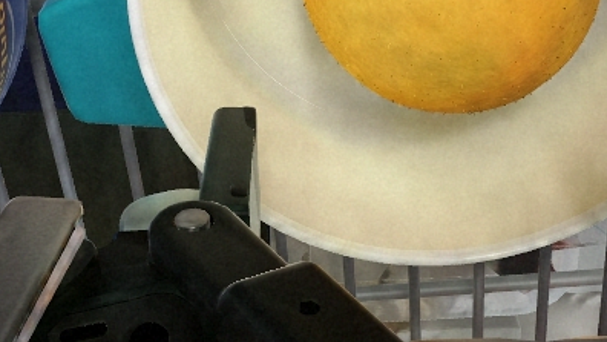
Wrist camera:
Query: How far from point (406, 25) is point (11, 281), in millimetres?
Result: approx. 96 mm
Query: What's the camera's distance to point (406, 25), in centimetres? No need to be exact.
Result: approx. 17 cm
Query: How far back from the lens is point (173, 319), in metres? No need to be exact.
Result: approx. 0.12 m
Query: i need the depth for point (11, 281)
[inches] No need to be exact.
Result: approx. 4 in
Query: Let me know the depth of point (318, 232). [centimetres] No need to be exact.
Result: approx. 20 cm
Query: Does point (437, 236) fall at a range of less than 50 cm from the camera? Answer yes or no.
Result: yes
